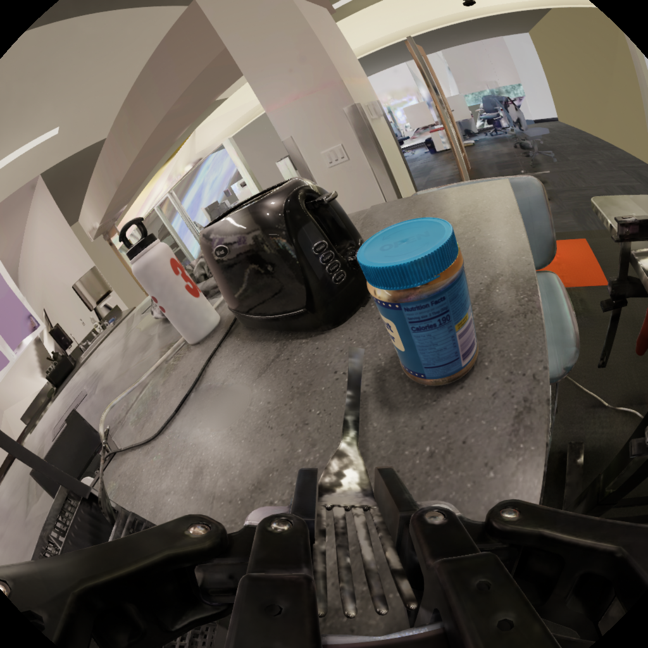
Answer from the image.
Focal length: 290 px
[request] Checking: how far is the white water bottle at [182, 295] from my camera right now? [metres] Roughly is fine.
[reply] Roughly 0.50 m.
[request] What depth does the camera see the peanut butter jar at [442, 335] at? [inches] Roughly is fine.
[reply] Around 8 in.
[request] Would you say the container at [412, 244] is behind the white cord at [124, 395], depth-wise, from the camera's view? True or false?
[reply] False
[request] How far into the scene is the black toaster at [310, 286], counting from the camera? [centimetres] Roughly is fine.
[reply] The black toaster at [310, 286] sits about 34 cm away.
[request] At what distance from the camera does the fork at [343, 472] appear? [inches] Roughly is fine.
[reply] Maybe 4 in.
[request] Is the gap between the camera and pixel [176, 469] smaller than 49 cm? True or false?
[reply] True
